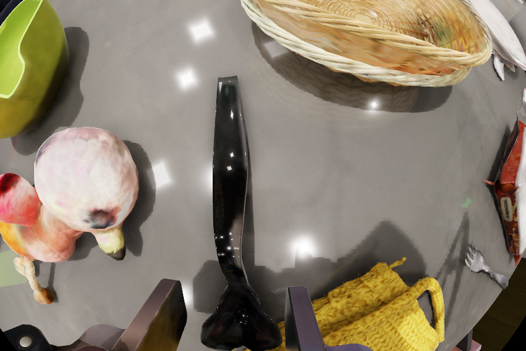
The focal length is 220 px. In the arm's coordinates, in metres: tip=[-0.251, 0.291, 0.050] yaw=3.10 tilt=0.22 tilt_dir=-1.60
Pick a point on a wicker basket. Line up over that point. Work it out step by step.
Wicker basket: pixel (288, 41)
Where the gripper would land: (246, 249)
Offset right in the picture ≈ 0.026 m
Offset up in the picture ≈ 0.127 m
Picture right, in the arm's axes = (cos(yaw), sin(yaw)) = (cos(3.10), sin(3.10)) = (-0.999, 0.042)
Picture up, in the arm's axes = (-sin(yaw), cos(yaw)) = (-0.042, -0.999)
Move = offset right × picture right + offset up × picture up = 0.026 × (-0.999, 0.042) + 0.127 × (-0.042, -0.999) = (-0.031, -0.126) m
Goal = tip + move = (-0.251, 0.291) + (-0.031, -0.126) = (-0.282, 0.165) m
Distance to move = √((-0.031)² + (-0.126)²) = 0.130 m
Lined up to begin with (within 0.02 m)? 0.130 ≥ 0.02, so no
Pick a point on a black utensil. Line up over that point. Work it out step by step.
Black utensil: pixel (241, 317)
Where the gripper would land: (246, 249)
Offset right in the picture ≈ -0.004 m
Offset up in the picture ≈ -0.057 m
Picture right, in the arm's axes = (cos(yaw), sin(yaw)) = (cos(3.10), sin(3.10)) = (-0.999, 0.042)
Picture up, in the arm's axes = (-sin(yaw), cos(yaw)) = (-0.042, -0.999)
Move = offset right × picture right + offset up × picture up = -0.004 × (-0.999, 0.042) + (-0.057) × (-0.042, -0.999) = (0.006, 0.057) m
Goal = tip + move = (-0.251, 0.291) + (0.006, 0.057) = (-0.245, 0.348) m
Distance to move = √(0.006² + 0.057²) = 0.057 m
Lined up to begin with (within 0.02 m)? 0.057 ≥ 0.02, so no
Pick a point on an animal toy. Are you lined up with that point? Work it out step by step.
Animal toy: pixel (74, 188)
Where the gripper would land: (246, 249)
Offset right in the picture ≈ -0.094 m
Offset up in the picture ≈ 0.038 m
Picture right, in the arm's axes = (cos(yaw), sin(yaw)) = (cos(3.10), sin(3.10)) = (-0.999, 0.042)
Picture up, in the arm's axes = (-sin(yaw), cos(yaw)) = (-0.042, -0.999)
Move = offset right × picture right + offset up × picture up = -0.094 × (-0.999, 0.042) + 0.038 × (-0.042, -0.999) = (0.092, -0.042) m
Goal = tip + move = (-0.251, 0.291) + (0.092, -0.042) = (-0.159, 0.249) m
Distance to move = √(0.092² + (-0.042)²) = 0.101 m
Lined up (within 0.02 m)? 0.101 ≥ 0.02, so no
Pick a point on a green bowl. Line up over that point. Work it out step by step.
Green bowl: pixel (34, 55)
Where the gripper would land: (246, 249)
Offset right in the picture ≈ -0.197 m
Offset up in the picture ≈ 0.148 m
Picture right, in the arm's axes = (cos(yaw), sin(yaw)) = (cos(3.10), sin(3.10)) = (-0.999, 0.042)
Picture up, in the arm's axes = (-sin(yaw), cos(yaw)) = (-0.042, -0.999)
Move = offset right × picture right + offset up × picture up = -0.197 × (-0.999, 0.042) + 0.148 × (-0.042, -0.999) = (0.191, -0.156) m
Goal = tip + move = (-0.251, 0.291) + (0.191, -0.156) = (-0.060, 0.135) m
Distance to move = √(0.191² + (-0.156)²) = 0.247 m
Lined up to begin with (within 0.02 m)? 0.247 ≥ 0.02, so no
